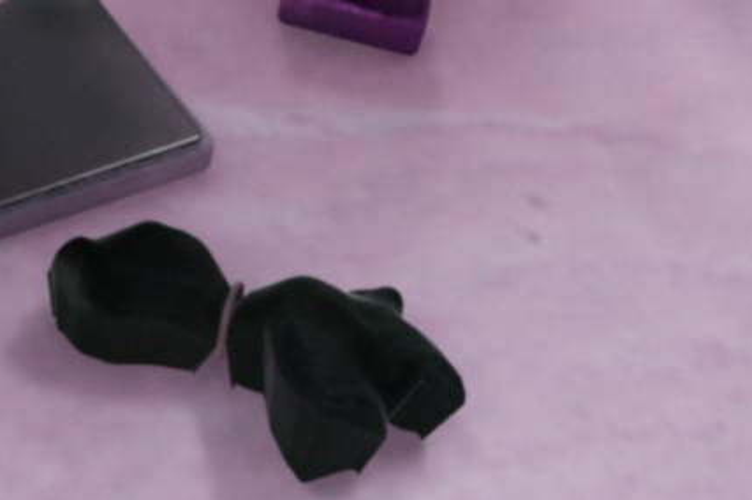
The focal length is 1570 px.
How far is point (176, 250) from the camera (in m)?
0.532
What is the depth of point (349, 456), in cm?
52.4
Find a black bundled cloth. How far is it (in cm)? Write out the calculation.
Location: (354, 375)
Edge pixels: (97, 237), (429, 433)
Size in the image = sqrt((429 - 97)^2 + (433 - 237)^2) = 386 px
Physical size: about 13.2 cm
Distance from the camera = focal length * physical size / size in the image = 1570 * 13.2 / 386 = 53.7 cm
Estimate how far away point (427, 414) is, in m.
0.541
